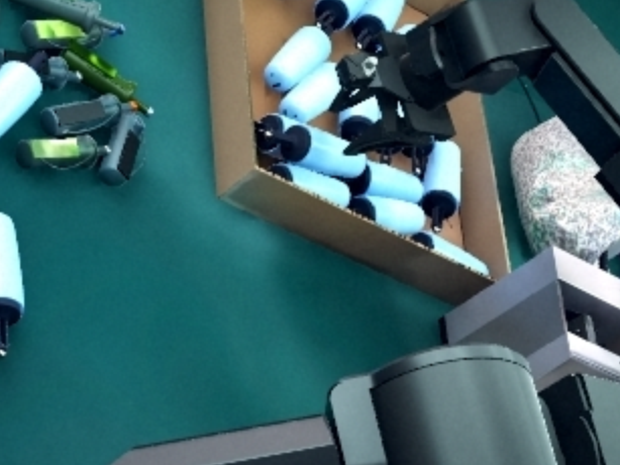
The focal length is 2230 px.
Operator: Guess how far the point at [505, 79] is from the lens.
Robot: 1.98 metres
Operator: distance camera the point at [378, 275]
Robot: 2.19 metres
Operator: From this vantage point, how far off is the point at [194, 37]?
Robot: 2.17 metres
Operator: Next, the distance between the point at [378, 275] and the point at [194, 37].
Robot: 0.29 metres
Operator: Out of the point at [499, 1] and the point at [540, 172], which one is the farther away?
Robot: the point at [540, 172]
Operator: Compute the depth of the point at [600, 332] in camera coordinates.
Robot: 2.19 metres
